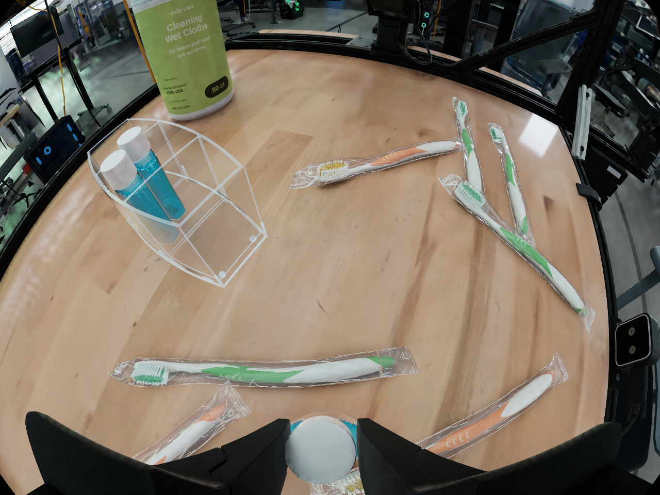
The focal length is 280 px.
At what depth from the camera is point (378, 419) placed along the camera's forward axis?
151 mm

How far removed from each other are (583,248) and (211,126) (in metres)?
0.479

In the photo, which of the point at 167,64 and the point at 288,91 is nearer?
the point at 167,64

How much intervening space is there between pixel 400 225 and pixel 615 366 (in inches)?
10.59

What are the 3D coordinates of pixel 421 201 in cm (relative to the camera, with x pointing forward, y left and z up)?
(24.4, -8.5, 4.2)

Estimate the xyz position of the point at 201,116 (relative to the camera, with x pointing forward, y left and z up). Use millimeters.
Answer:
(325, 179, 182)

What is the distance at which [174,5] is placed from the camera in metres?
0.186

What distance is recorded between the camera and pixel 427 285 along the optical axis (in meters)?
0.201

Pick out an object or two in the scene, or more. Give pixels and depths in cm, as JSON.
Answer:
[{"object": "green toothbrush", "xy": [528, 251], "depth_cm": 20.2}, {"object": "clear plastic divided holder", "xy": [175, 219], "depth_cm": 19.0}, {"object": "orange toothbrush", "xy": [380, 163], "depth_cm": 25.5}, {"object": "green canister", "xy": [174, 38], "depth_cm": 21.9}]

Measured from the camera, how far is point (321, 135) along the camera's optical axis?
0.970 ft

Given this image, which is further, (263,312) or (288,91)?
(288,91)

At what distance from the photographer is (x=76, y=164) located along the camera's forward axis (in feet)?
0.945

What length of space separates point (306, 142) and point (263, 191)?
83 millimetres

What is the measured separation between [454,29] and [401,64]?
0.435 metres

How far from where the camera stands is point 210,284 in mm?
200

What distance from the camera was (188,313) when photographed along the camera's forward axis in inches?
7.35

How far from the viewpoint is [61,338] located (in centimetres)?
16.4

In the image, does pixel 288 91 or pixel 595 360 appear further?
pixel 288 91
